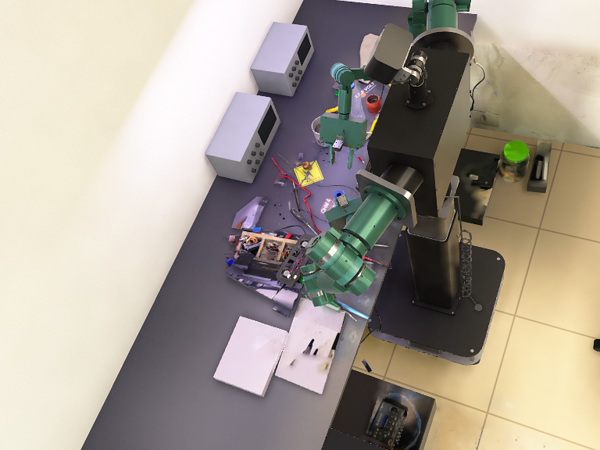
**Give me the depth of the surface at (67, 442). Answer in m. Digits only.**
2.13

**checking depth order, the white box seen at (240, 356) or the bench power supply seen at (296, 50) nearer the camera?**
white box

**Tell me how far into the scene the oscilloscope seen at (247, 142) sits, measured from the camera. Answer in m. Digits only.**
2.47

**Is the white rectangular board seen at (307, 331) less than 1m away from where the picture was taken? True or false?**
False

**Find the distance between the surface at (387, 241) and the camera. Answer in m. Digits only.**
2.32

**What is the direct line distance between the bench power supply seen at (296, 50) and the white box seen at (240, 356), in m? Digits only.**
1.27

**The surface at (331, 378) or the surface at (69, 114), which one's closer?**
surface at (69, 114)

